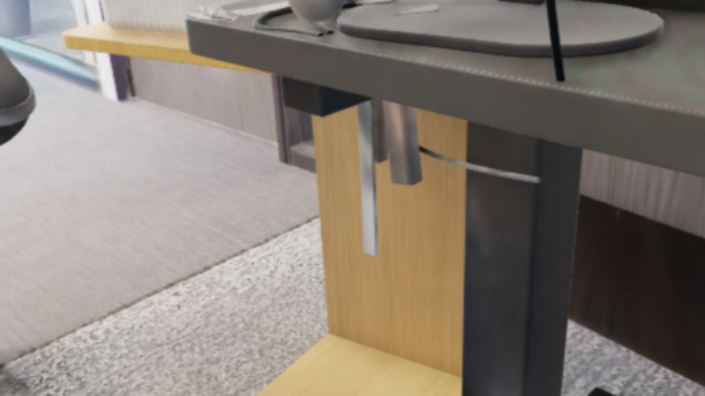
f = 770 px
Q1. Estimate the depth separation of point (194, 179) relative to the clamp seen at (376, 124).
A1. approx. 1.47 m

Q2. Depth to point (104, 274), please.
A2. approx. 1.71 m

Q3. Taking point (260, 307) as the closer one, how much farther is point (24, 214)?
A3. approx. 0.47 m

